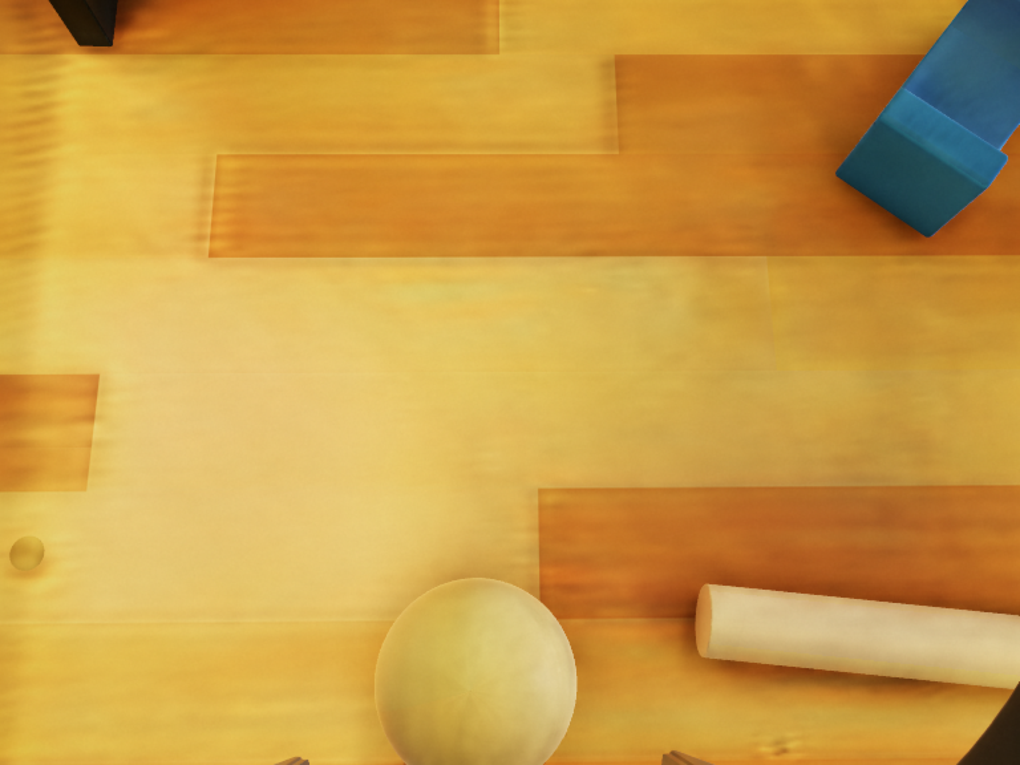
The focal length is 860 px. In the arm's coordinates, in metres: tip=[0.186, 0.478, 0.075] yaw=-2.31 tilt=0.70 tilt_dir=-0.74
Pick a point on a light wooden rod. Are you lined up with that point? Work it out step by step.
Light wooden rod: at (972, 659)
Going straight down, the gripper lands: below the image
Gap right in the image ≈ 0.103 m
Gap up in the image ≈ 0.016 m
Image right, in the arm's axes = (cos(yaw), sin(yaw)) = (cos(-2.31), sin(-2.31)) = (-0.674, -0.739)
Image up, in the arm's axes = (-sin(yaw), cos(yaw)) = (0.739, -0.674)
Move = gap right · image right + gap up · image up = 0.103 · (-0.674, -0.739) + 0.016 · (0.739, -0.674) = (-0.058, -0.087) m
New position = tip + move = (0.186, 0.478) + (-0.058, -0.087) = (0.128, 0.391) m
Length of the move = √((-0.058)² + (-0.087)²) = 0.105 m
Lined up (within 0.02 m)? 0.105 ≥ 0.02, so no
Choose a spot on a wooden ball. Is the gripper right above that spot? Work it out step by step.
Wooden ball: at (484, 639)
Going straight down, the gripper lands: below the image
Gap right in the image ≈ 0.000 m
Gap up in the image ≈ 0.023 m
Image right, in the arm's axes = (cos(yaw), sin(yaw)) = (cos(-2.31), sin(-2.31)) = (-0.674, -0.739)
Image up, in the arm's axes = (-sin(yaw), cos(yaw)) = (0.739, -0.674)
Move = gap right · image right + gap up · image up = 0.000 · (-0.674, -0.739) + 0.023 · (0.739, -0.674) = (0.017, -0.016) m
New position = tip + move = (0.186, 0.478) + (0.017, -0.016) = (0.203, 0.462) m
Length of the move = √(0.017² + (-0.016)²) = 0.023 m
Lined up (within 0.02 m)? 0.023 ≥ 0.02, so no
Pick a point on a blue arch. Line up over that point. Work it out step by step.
Blue arch: at (927, 161)
Going straight down, the gripper lands: below the image
Gap right in the image ≈ 0.104 m
Gap up in the image ≈ 0.128 m
Image right, in the arm's axes = (cos(yaw), sin(yaw)) = (cos(-2.31), sin(-2.31)) = (-0.674, -0.739)
Image up, in the arm's axes = (-sin(yaw), cos(yaw)) = (0.739, -0.674)
Move = gap right · image right + gap up · image up = 0.104 · (-0.674, -0.739) + 0.128 · (0.739, -0.674) = (0.024, -0.163) m
New position = tip + move = (0.186, 0.478) + (0.024, -0.163) = (0.210, 0.315) m
Length of the move = √(0.024² + (-0.163)²) = 0.165 m
Already lined up (within 0.02 m)? 0.165 ≥ 0.02, so no
